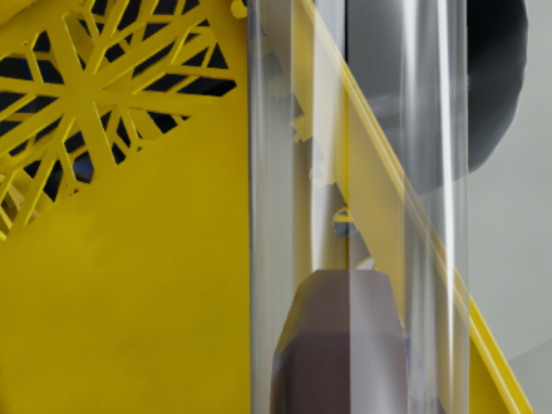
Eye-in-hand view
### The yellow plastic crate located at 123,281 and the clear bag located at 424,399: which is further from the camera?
yellow plastic crate

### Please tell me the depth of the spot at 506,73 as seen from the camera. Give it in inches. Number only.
29.6

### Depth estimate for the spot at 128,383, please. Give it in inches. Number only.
14.6

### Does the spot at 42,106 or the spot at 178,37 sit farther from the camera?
spot at 42,106

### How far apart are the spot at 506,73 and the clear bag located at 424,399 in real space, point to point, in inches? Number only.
26.3

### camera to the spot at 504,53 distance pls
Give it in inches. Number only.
29.0

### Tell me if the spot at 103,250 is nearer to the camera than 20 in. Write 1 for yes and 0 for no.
1

